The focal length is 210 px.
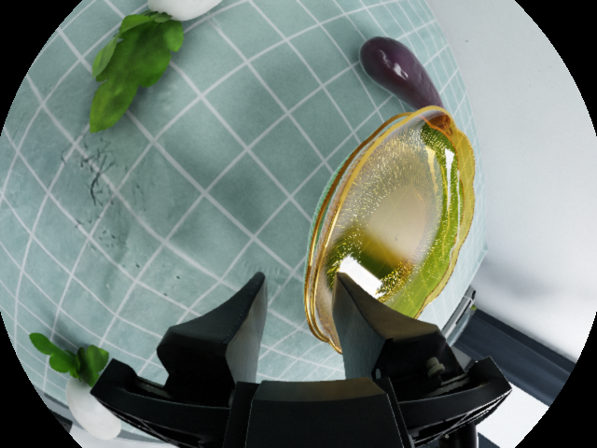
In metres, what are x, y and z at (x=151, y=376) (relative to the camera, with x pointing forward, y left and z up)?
(0.136, 0.144, -0.149)

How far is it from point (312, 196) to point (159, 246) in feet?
0.380

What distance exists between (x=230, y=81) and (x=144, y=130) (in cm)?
6.2

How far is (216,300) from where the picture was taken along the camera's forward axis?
147 millimetres

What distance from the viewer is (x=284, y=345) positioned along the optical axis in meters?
0.195

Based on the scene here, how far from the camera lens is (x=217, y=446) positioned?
25 millimetres

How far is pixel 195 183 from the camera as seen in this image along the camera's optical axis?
12.0cm

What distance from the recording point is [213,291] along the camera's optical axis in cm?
14.3

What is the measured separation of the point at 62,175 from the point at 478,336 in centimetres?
140.7

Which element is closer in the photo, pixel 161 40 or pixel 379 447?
pixel 379 447

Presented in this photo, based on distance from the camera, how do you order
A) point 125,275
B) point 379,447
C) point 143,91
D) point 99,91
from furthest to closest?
point 125,275, point 143,91, point 99,91, point 379,447

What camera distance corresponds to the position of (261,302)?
0.321 ft

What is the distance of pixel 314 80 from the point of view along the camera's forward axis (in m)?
0.138

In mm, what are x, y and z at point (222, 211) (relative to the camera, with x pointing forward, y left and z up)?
(134, 50, 8)

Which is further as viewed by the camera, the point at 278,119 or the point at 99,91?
the point at 278,119

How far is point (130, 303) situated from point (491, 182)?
65.3 centimetres

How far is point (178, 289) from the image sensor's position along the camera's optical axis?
5.19 inches
